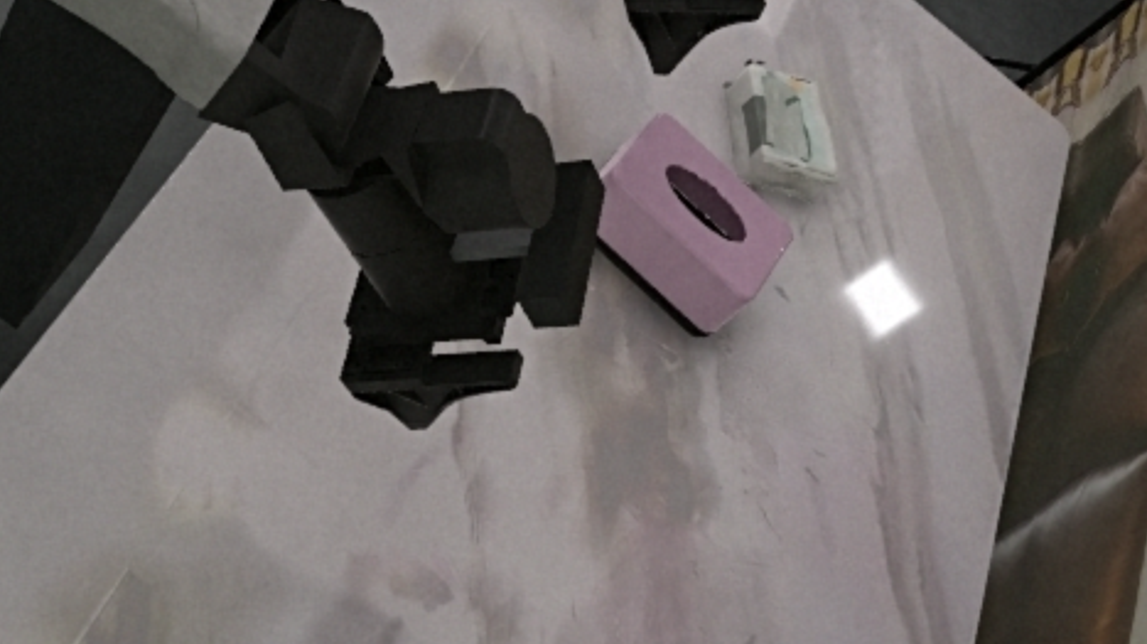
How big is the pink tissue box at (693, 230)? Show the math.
Actual size ≈ 16.6 cm
Edges: (612, 155), (758, 290)
Size in the image = √((758 - 612)² + (290 - 155)²) = 199 px
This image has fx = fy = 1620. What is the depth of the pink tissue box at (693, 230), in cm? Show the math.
Distance = focal length · actual size / size in the image = 1620 · 16.6 / 199 = 135.1 cm
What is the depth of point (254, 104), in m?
0.759
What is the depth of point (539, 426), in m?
1.264
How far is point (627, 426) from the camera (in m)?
1.307
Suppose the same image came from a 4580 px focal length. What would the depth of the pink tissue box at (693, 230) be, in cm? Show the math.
Distance = focal length · actual size / size in the image = 4580 · 16.6 / 199 = 382.1 cm
